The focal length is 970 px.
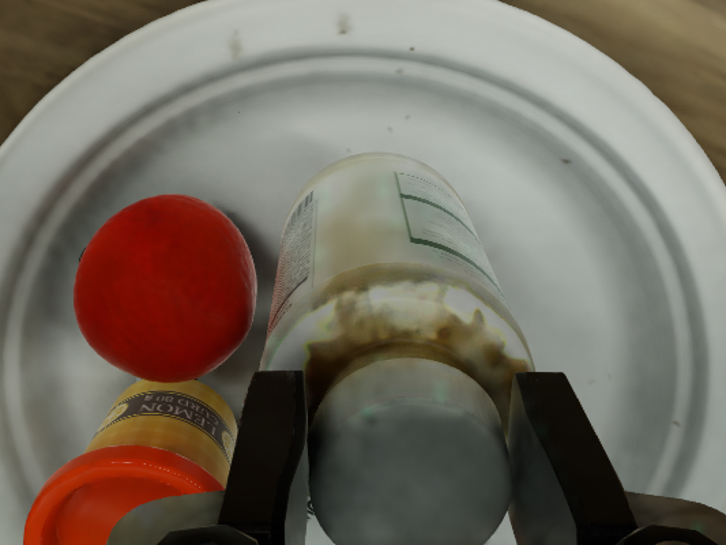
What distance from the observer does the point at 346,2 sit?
215mm

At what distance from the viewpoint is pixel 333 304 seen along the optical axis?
0.448ft

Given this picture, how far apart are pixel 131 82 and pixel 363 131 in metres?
0.059

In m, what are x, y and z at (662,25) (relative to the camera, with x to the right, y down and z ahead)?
(0.074, -0.061, 0.239)

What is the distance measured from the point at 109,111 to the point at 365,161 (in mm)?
66

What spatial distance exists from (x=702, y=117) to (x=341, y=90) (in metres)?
0.092

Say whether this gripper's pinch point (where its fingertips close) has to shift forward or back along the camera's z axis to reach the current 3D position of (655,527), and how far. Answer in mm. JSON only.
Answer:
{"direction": "back", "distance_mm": 42}

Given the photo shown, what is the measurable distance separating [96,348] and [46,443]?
0.055 meters

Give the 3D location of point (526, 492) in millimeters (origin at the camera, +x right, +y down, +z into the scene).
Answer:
(20, 27, 121)

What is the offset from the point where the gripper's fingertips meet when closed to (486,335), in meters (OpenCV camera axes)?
(0.012, -0.013, 0.003)

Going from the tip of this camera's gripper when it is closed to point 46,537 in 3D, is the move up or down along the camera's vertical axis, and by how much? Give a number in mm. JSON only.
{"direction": "down", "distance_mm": 40}

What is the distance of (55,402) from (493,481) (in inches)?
7.02

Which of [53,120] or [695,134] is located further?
[695,134]

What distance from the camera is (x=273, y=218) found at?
0.253 meters

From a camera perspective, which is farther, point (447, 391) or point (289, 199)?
point (289, 199)

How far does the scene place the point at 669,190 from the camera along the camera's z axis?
231 millimetres

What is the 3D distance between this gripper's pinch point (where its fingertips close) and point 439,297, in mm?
19

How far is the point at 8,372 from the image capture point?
0.253 m

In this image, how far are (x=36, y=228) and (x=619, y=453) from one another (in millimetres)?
171

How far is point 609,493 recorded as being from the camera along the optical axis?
0.103 metres

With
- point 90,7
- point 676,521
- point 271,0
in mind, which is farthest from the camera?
point 90,7

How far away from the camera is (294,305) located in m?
0.142

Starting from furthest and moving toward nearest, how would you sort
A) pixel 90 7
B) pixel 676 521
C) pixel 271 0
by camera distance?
pixel 90 7
pixel 271 0
pixel 676 521

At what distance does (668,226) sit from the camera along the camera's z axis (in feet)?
0.779

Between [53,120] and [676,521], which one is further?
[53,120]

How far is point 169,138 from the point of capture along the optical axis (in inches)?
9.55

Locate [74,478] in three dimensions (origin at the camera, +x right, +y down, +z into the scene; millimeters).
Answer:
(-65, 46, 215)
